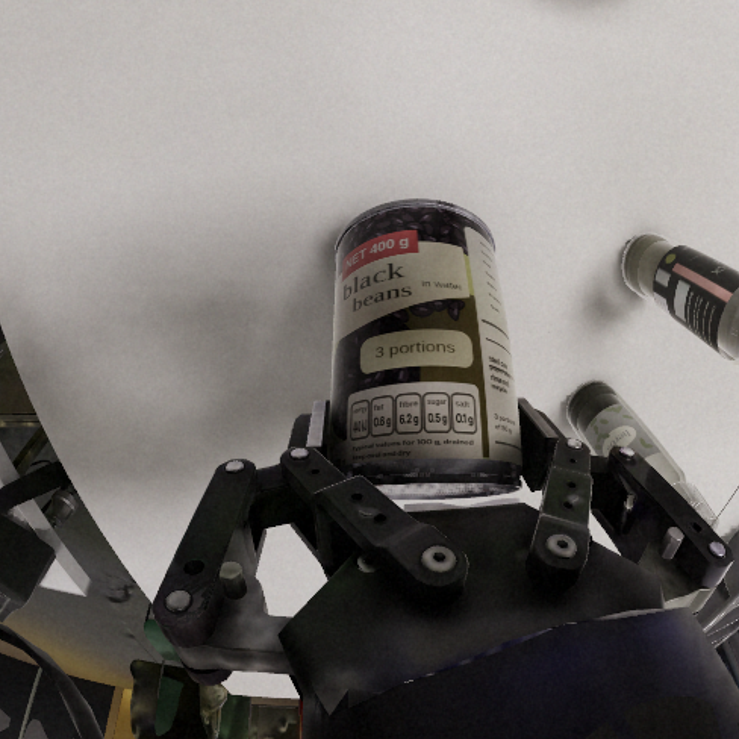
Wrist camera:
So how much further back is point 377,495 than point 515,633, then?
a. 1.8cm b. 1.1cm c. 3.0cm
c.
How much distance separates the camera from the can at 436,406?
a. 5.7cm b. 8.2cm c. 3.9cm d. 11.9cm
d.
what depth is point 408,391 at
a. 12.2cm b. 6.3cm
a.
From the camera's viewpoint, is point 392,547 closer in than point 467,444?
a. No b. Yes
b.
